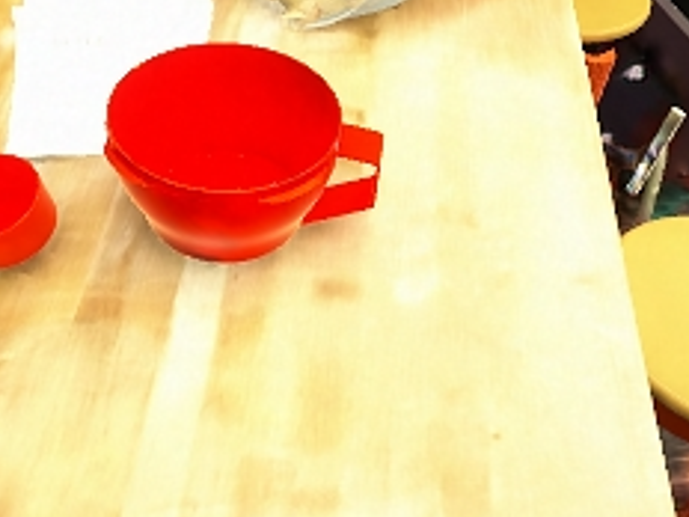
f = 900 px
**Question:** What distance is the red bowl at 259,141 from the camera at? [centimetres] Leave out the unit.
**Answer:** 61.8

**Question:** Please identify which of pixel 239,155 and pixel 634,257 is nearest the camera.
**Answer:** pixel 239,155

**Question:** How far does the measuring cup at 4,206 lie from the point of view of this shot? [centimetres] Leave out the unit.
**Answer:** 56.5

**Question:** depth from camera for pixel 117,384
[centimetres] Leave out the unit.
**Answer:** 50.4

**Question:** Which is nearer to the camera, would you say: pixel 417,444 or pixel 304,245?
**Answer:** pixel 417,444

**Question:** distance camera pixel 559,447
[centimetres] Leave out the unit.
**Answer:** 50.1

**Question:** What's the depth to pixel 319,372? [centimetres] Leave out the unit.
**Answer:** 52.0

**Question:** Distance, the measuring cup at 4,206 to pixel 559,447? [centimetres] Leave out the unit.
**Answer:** 35.7

